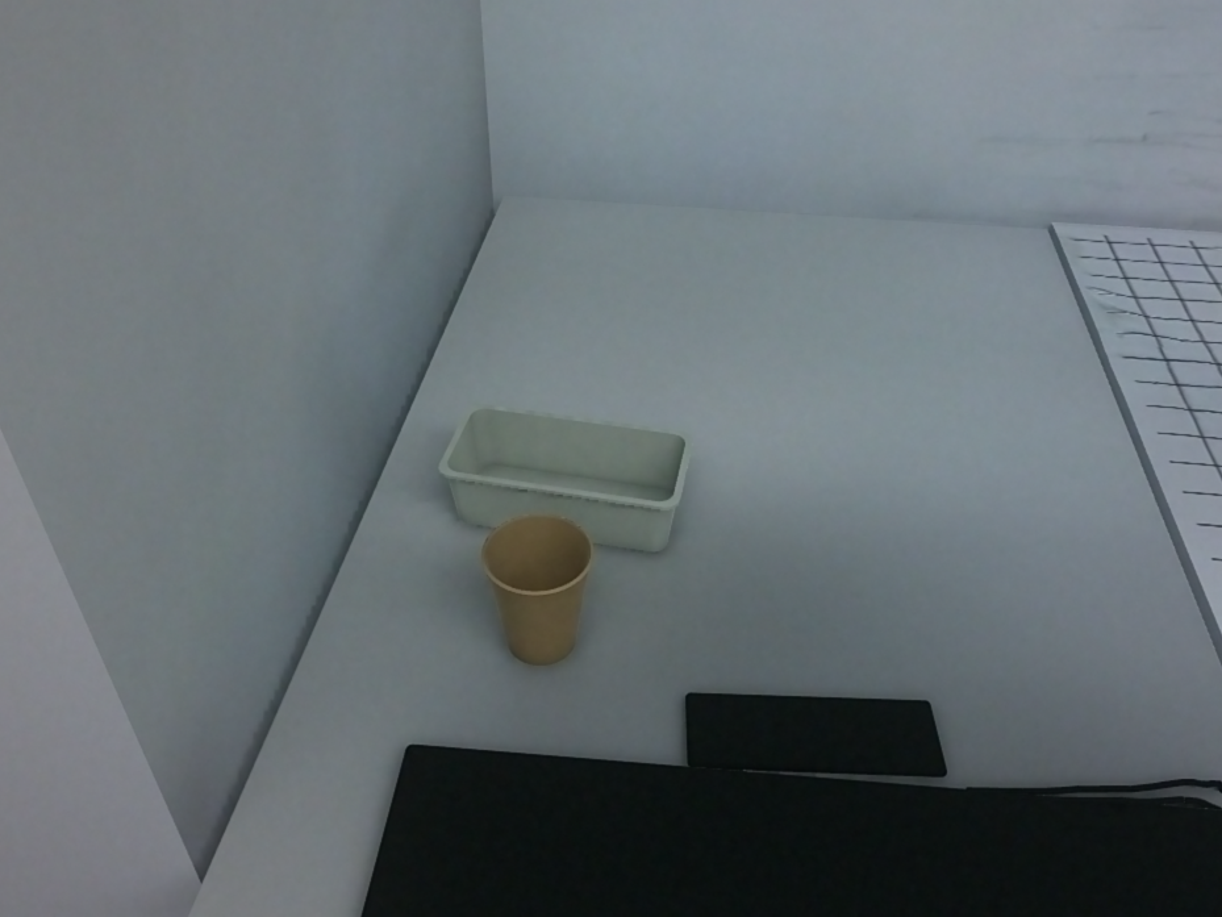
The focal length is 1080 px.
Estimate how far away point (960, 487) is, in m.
0.928
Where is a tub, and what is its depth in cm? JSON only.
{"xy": [604, 458], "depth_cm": 91.7}
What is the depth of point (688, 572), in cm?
85.1
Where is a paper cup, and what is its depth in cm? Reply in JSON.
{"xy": [536, 590], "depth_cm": 80.7}
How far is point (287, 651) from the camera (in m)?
0.800
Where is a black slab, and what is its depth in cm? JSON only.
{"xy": [795, 738], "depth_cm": 72.1}
